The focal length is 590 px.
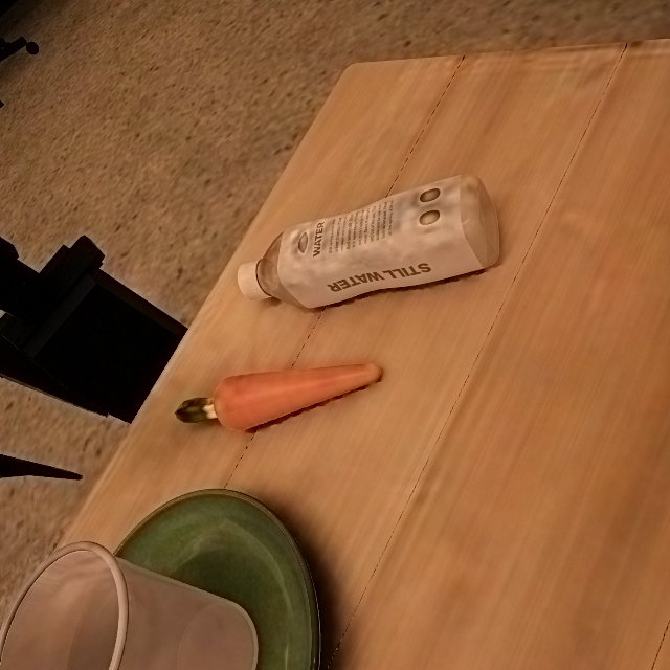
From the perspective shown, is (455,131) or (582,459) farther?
(455,131)

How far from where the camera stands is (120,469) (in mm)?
528

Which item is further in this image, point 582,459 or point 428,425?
point 428,425

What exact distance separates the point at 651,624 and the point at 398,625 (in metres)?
0.133

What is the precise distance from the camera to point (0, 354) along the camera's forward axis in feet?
1.095

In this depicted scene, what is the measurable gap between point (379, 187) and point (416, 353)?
178 millimetres

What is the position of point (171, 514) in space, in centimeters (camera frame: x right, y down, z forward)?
(-11.9, 13.0, 42.6)

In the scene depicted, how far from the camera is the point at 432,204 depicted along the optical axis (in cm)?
40.3

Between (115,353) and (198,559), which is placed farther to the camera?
(115,353)

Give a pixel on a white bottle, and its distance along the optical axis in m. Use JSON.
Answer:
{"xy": [393, 245], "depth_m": 0.409}

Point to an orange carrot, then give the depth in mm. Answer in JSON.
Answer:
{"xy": [246, 408], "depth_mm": 438}

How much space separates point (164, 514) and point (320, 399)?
0.460 ft

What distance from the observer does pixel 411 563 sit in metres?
0.355

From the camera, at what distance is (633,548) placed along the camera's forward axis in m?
0.301

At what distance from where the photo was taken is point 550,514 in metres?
0.328

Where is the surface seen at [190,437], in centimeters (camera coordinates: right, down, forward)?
(-12.4, 8.7, 50.2)

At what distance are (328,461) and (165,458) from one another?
0.542 feet

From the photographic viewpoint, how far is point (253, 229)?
592 mm

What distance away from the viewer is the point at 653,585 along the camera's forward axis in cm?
28.9
